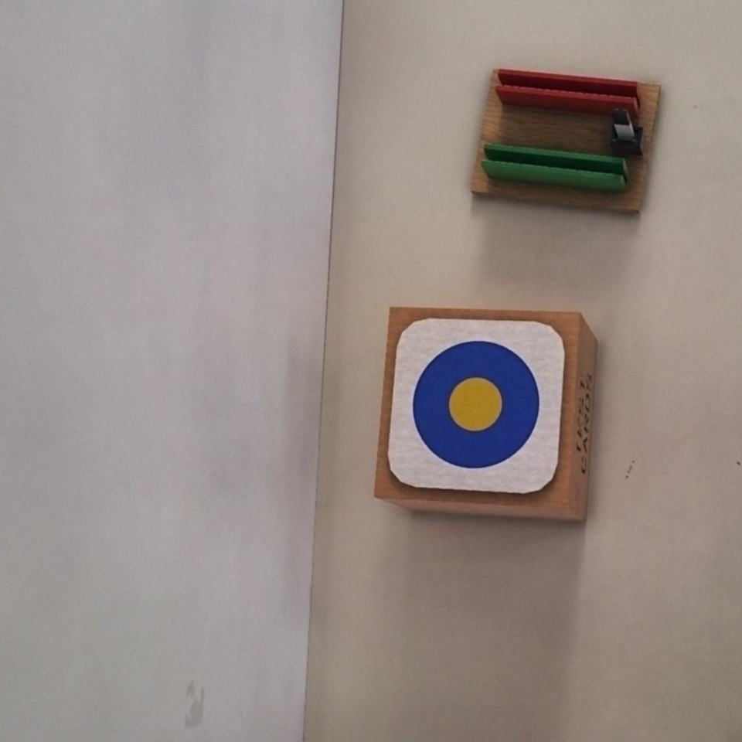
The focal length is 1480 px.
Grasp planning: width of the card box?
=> 16 cm
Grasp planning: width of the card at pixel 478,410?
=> 12 cm
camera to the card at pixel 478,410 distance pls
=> 105 cm
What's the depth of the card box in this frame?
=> 106 cm
